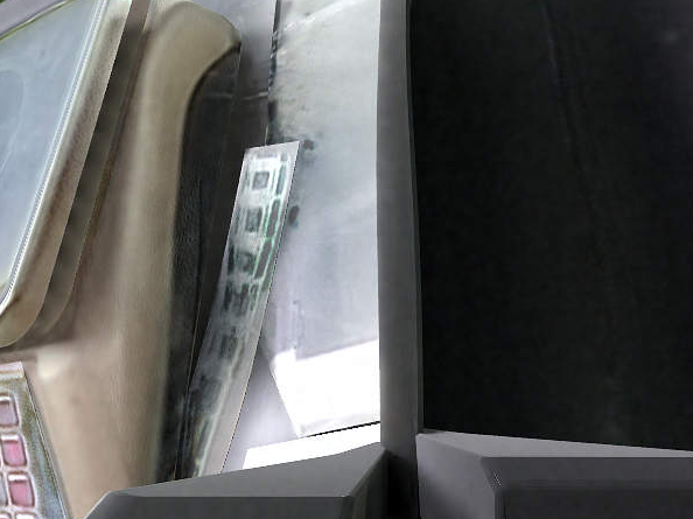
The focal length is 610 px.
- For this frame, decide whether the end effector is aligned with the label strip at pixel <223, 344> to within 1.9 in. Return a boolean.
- False
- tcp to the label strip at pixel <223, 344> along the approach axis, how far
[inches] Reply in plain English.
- Looking down the gripper's axis, the fingertips are behind the label strip at pixel <223, 344> by 8.1 in.
